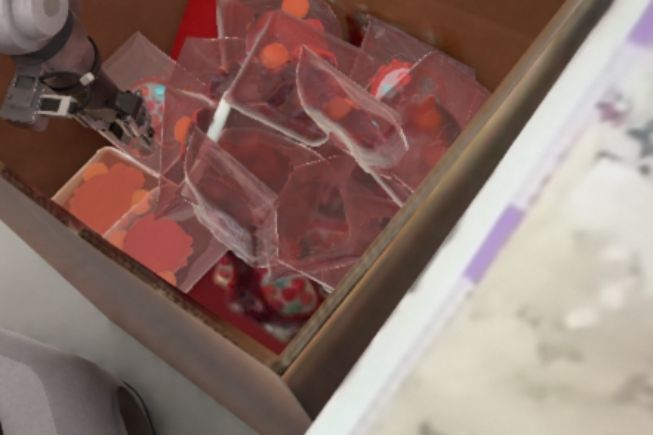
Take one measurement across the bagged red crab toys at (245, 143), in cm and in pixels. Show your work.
Real size ≈ 20.5 cm
Opposite edges: (163, 110), (322, 174)
Size in pixels = √((322 - 163)² + (174 - 110)²) = 171 px
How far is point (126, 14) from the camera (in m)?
1.00
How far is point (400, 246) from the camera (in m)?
0.47
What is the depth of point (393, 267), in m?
0.47
